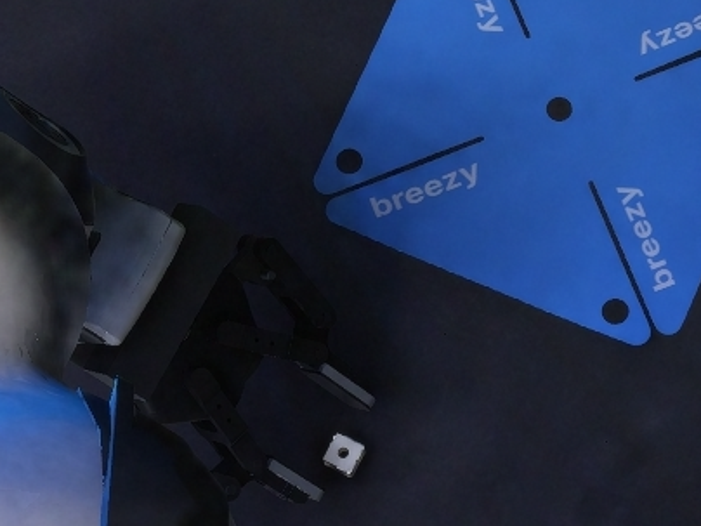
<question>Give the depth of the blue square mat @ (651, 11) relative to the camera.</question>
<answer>The depth is 1.47m.</answer>
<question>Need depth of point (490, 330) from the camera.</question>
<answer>Depth: 1.43m.</answer>
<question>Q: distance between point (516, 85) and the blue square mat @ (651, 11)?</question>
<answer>Best guess: 0.08m.</answer>
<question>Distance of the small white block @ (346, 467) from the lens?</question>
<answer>Maybe 1.40m.</answer>
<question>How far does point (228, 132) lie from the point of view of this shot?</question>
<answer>It's roughly 1.47m from the lens.</answer>
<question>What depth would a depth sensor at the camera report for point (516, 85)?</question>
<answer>Estimated at 1.46m.</answer>
